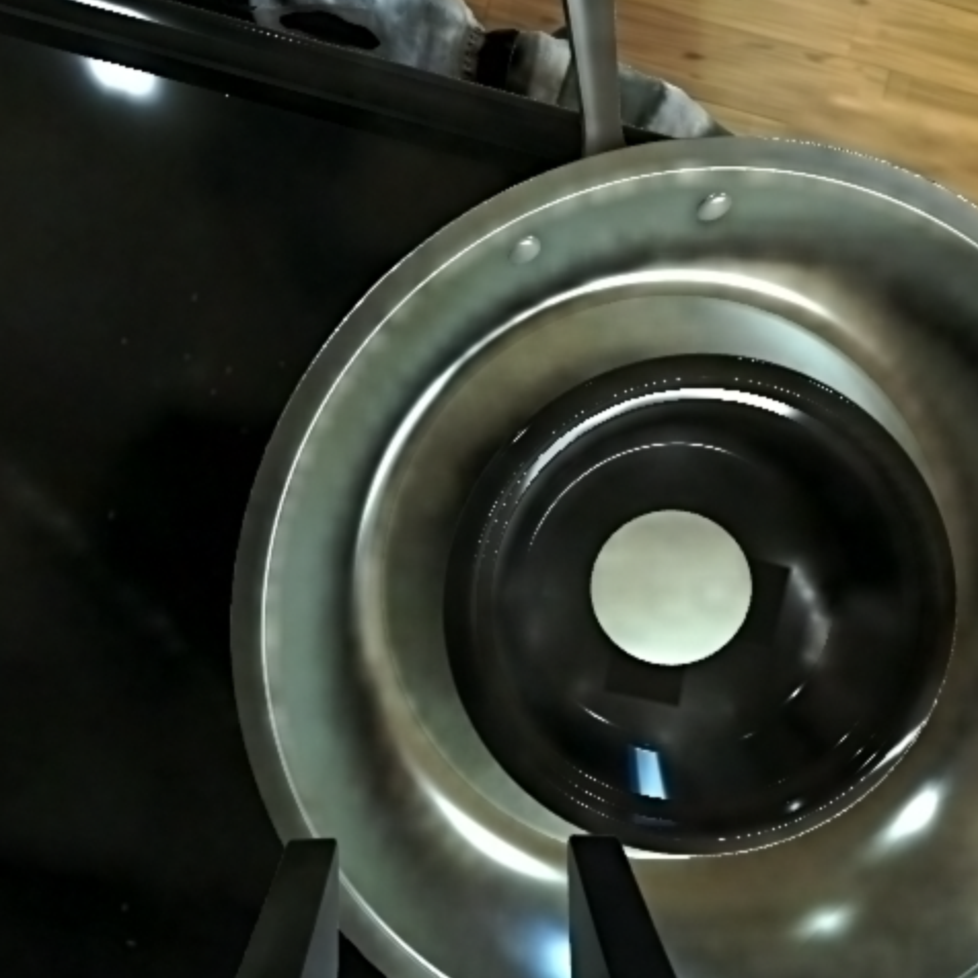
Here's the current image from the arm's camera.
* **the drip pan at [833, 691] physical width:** 18.4 cm.
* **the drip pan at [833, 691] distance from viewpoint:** 23.2 cm.
